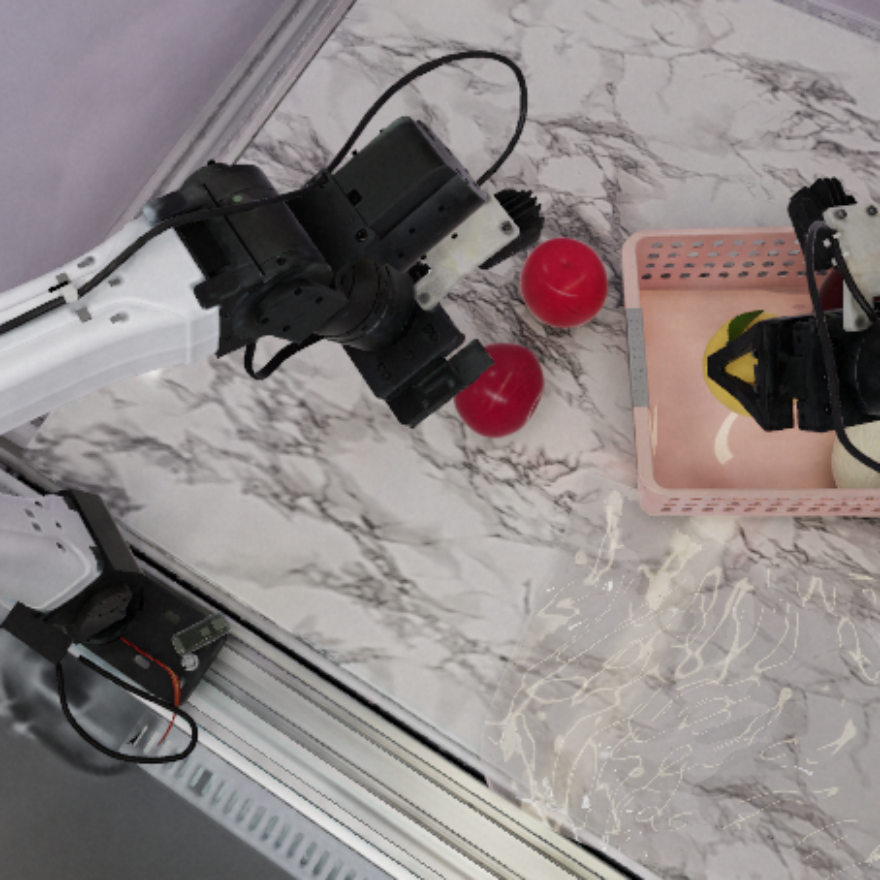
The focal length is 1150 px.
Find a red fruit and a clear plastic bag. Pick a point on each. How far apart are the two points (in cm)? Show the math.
Red fruit: at (561, 276), depth ≈ 89.3 cm
Clear plastic bag: at (683, 735), depth ≈ 81.9 cm
Offset across the image ≈ 34.2 cm
Depth offset = 89.3 − 81.9 = 7.4 cm
Straight-line distance = √(offset across the image² + depth offset²) = √(34.2² + 7.4²) = 35.0 cm
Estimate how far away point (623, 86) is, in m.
1.016
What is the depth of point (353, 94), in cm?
104.6
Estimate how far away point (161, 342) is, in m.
0.541
